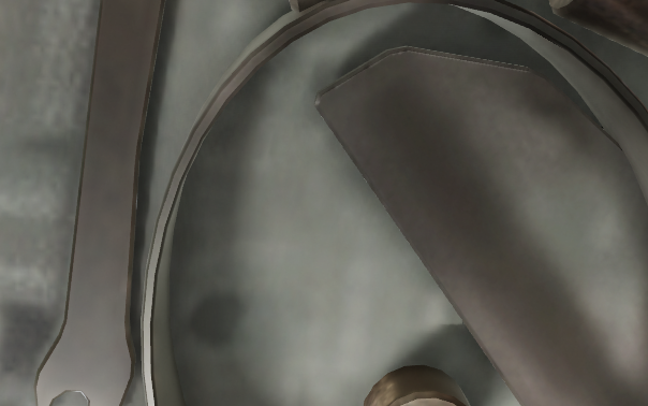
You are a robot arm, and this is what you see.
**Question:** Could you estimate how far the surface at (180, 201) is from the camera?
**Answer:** That's 185mm.

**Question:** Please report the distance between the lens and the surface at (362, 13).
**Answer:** I'd estimate 182mm.

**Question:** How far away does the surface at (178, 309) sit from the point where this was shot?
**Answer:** 188mm.

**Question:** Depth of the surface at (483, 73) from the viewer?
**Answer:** It's roughly 176mm from the lens.

